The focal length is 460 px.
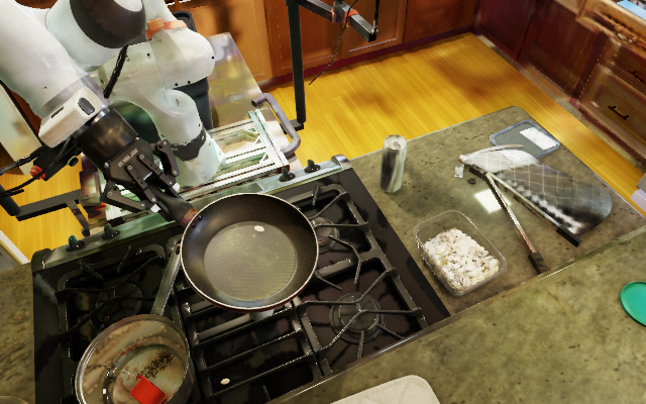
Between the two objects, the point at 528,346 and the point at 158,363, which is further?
the point at 158,363

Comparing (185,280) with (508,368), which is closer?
(508,368)

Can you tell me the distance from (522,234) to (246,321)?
25.32 inches

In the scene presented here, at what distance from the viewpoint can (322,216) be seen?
112.8 centimetres

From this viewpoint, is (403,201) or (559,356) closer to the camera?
(559,356)

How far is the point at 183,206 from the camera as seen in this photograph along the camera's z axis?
2.339ft

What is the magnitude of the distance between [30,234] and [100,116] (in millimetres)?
1988

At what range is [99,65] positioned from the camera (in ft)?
2.250

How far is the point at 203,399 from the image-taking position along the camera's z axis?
33.72 inches

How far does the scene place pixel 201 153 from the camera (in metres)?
1.227

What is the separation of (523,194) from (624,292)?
0.393m

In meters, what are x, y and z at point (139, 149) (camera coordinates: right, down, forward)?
(-0.272, -0.077, 0.690)

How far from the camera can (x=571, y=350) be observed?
2.391ft

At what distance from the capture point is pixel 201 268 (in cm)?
69.4

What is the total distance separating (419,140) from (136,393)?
0.922 m

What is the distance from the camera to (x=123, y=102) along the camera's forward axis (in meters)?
1.224

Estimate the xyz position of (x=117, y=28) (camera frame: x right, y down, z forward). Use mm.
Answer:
(-273, -230, 619)
